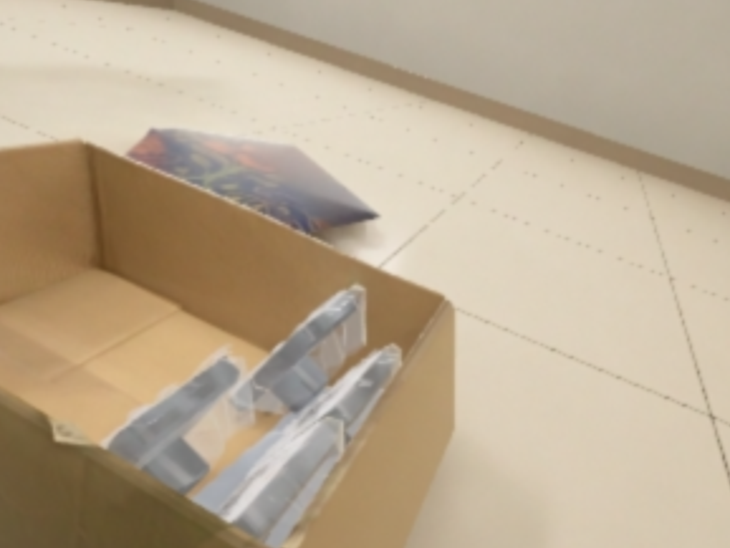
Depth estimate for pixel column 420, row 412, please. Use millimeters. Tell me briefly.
I'd estimate 373 mm.
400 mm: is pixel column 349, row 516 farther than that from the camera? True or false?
false
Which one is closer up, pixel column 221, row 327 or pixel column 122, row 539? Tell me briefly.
I'd say pixel column 122, row 539.
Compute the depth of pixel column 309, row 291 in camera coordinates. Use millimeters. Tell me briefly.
That's 515 mm.
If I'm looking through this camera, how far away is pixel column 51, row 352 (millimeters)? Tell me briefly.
513 mm or so.
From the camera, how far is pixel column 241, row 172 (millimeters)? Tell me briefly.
Approximately 958 mm.
